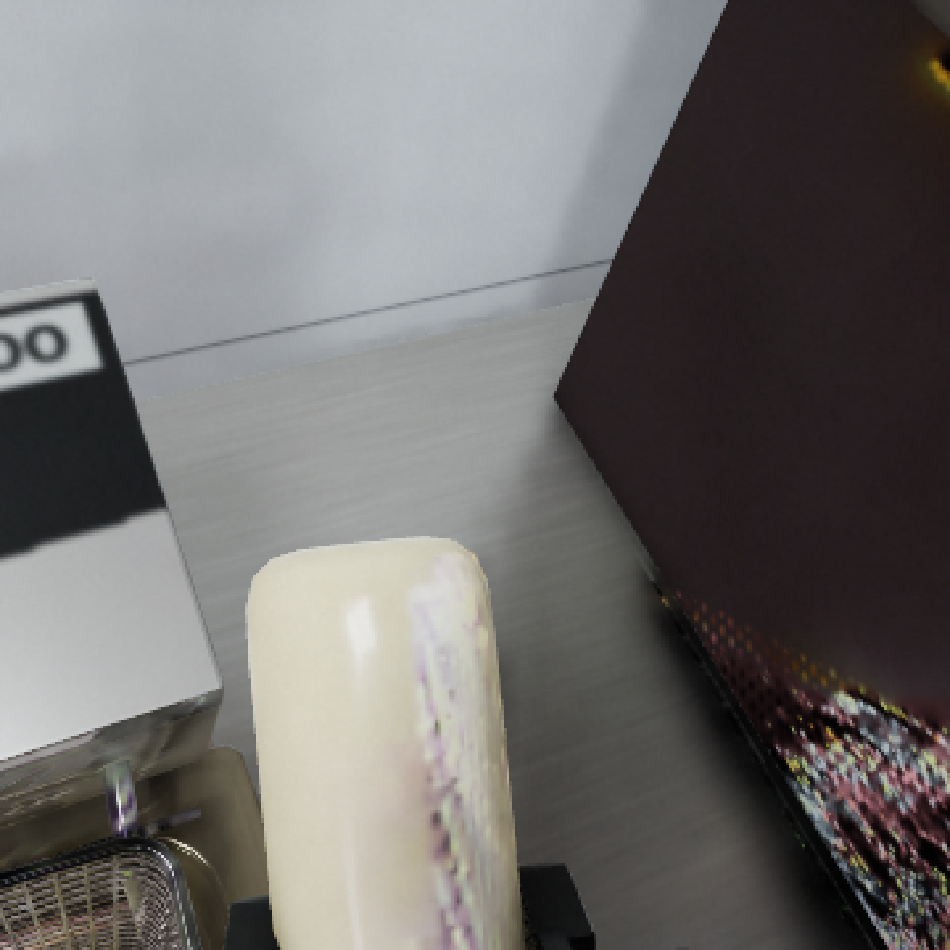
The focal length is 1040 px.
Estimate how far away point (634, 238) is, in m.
0.53
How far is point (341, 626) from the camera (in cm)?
14.7
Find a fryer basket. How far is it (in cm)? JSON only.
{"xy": [167, 935], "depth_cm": 30.6}
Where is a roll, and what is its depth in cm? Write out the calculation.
Location: (347, 861)
Opposite edges: (258, 761), (506, 739)
Span in pixels = sqrt((506 - 258)^2 + (761 - 739)^2) = 249 px
Physical span: about 3.8 cm
Distance = focal length * physical span / span in pixels = 1040 * 3.8 / 249 = 15.9 cm
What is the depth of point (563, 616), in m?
0.56
